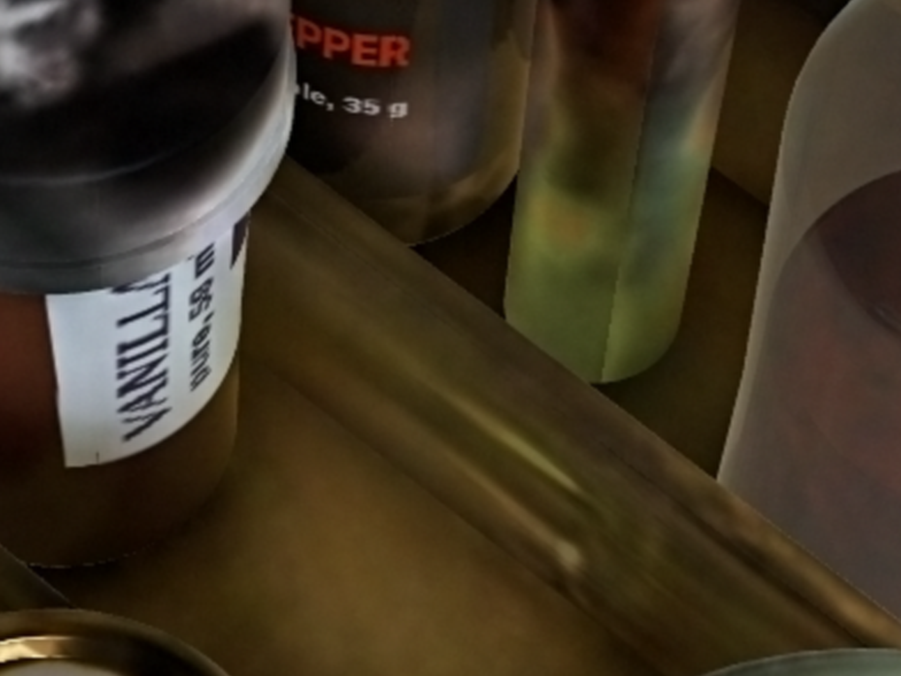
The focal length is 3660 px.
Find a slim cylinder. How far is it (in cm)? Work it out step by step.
Pixel: (633, 19)
Edge pixels: (529, 70), (723, 91)
Span in the image = √((723 − 529)² + (91 − 70)²) = 195 px
Actual span ≈ 2.3 cm
Depth = focal length × actual span ÷ span in the image = 3660 × 2.3 ÷ 195 = 43.2 cm
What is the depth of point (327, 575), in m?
0.455
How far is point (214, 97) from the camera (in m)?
0.379
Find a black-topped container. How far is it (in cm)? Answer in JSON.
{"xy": [17, 31], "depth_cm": 38.1}
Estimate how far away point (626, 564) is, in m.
0.437
